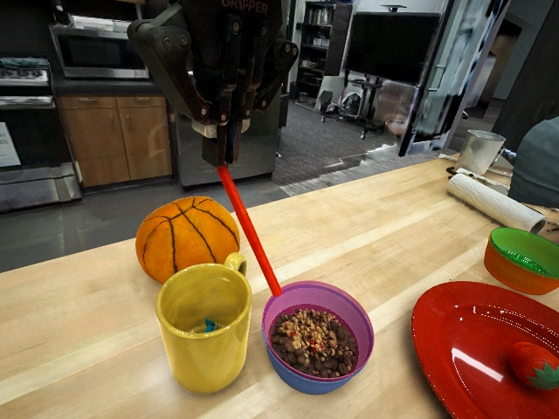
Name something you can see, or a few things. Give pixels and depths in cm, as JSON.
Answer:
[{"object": "yellow mug", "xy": [211, 368], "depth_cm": 26.5}, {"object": "red cylinder", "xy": [224, 178], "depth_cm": 24.7}, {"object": "orange bowl", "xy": [530, 287], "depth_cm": 44.4}, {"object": "white paper roll", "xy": [498, 202], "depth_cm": 62.8}]

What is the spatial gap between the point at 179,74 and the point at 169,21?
26mm

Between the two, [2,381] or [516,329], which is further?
[516,329]

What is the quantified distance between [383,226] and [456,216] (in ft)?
0.64

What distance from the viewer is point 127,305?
0.37 meters

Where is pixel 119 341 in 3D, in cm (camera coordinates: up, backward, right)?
(-15.1, -33.0, -18.3)

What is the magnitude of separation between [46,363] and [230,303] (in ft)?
0.65

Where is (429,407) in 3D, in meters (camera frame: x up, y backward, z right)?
(-0.207, -0.302, 0.156)

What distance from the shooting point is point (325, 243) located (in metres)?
0.52

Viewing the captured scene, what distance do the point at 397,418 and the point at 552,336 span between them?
25.7cm

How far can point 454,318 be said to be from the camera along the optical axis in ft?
1.29

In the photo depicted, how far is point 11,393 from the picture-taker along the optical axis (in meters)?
0.28

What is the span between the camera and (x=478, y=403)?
1.004ft

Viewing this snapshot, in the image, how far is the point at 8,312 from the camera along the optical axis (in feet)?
1.14

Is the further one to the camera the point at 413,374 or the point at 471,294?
the point at 471,294

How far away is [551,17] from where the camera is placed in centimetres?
106.7

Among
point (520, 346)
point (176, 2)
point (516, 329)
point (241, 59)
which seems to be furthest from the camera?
point (516, 329)

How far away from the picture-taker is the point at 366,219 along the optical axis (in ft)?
1.97
